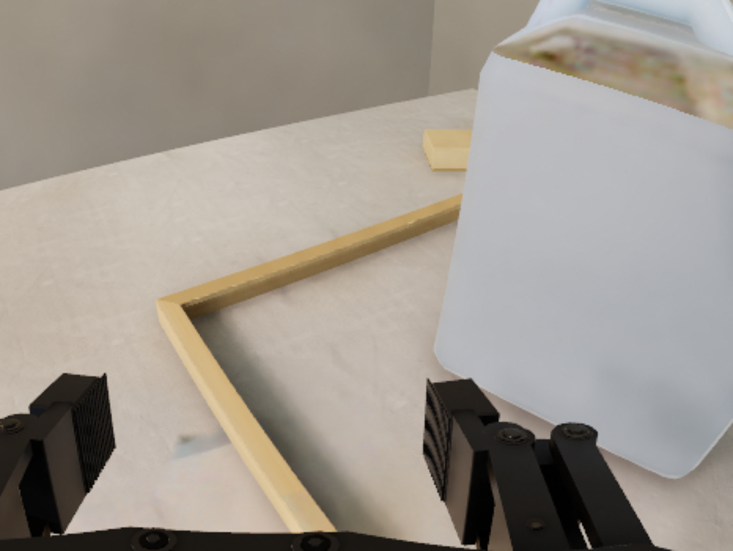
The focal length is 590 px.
What planar move lines the claw up with the plastic jug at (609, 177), no forward motion? Don't use digits. Right: one hundred twenty-seven millimetres / up: forty-one millimetres
What planar move lines the claw up with the spot at (581, 247), no forward motion? Don't use digits. Right: one hundred twenty-five millimetres / up: ten millimetres
What planar move lines the claw up with the spot at (702, 214), no forward motion? Don't use digits. Right: one hundred fifty-three millimetres / up: twenty-nine millimetres
What planar move lines the claw up with the spot at (689, 158), no forward motion? Don't use digits. Right: one hundred forty-five millimetres / up: fifty millimetres
How far away from the viewer does the plastic jug sit? Don't use digits. Two hundred five millimetres
